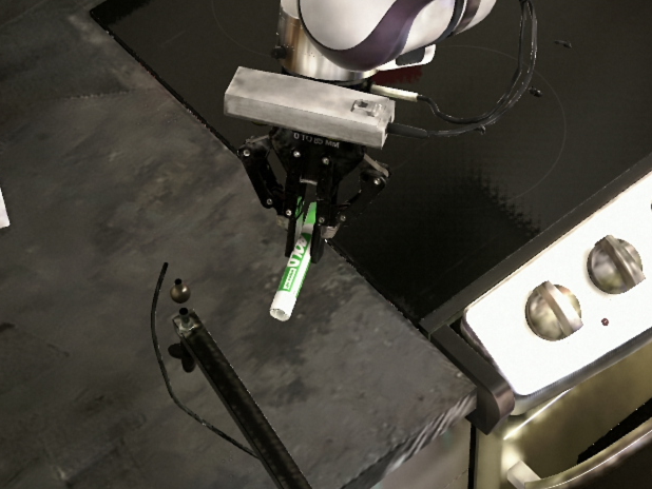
What distance is the stove knob at <605, 267> from the camera at? -> Estimated at 1.73 meters.
How far is the green marker at <287, 291> from me, looking through this camera? -> 1.61 meters.
Let me know the depth of the spot at pixel <639, 203>. -> The camera is 1.78 meters from the spot at pixel <639, 203>.
The spot at pixel <169, 26> — depth? -> Depth: 1.92 meters.
Tell me the depth offset from the spot at pixel <358, 50> to the spot at pixel <183, 0>. -> About 0.55 meters further away.
For this image, determine the depth of the spot at pixel <609, 449>. -> 1.81 meters, roughly.
What's the depth to the spot at pixel <126, 314>? -> Roughly 1.73 meters from the viewpoint.
Find the distance between the spot at pixel <601, 282> and the camera. -> Its depth is about 1.73 meters.
